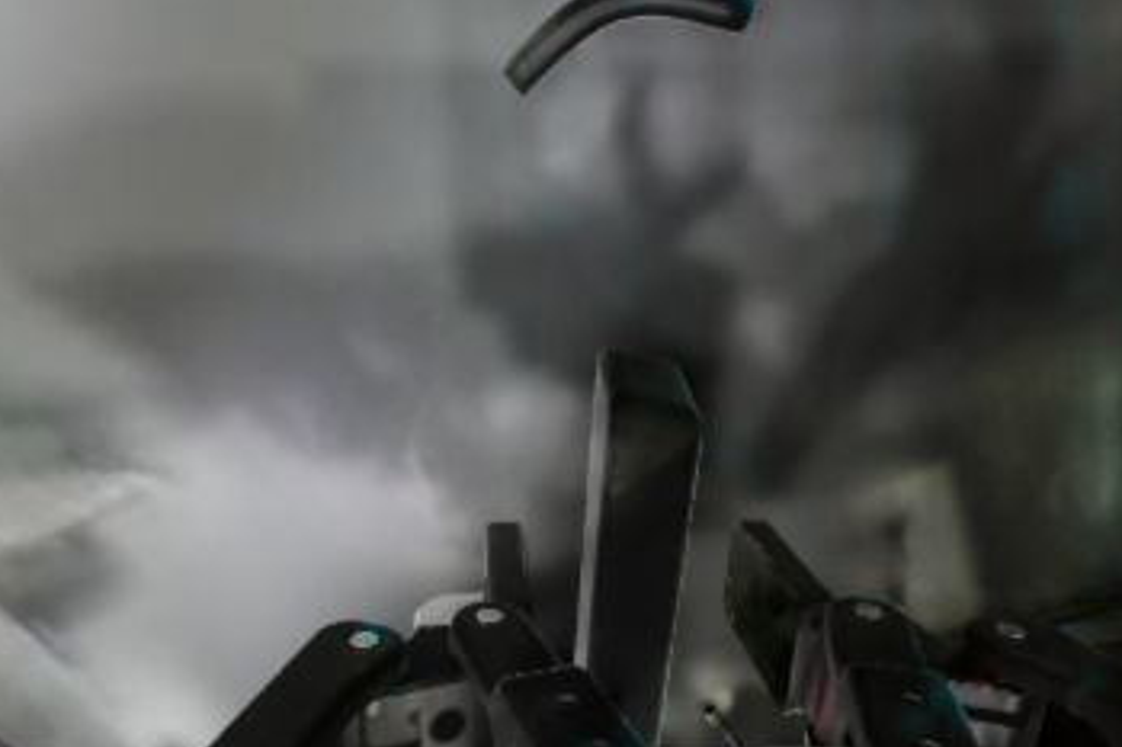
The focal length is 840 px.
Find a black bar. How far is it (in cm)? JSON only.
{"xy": [623, 591], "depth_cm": 16.3}
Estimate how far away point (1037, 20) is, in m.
0.130
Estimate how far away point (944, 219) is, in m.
0.148
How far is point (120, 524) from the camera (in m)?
0.181
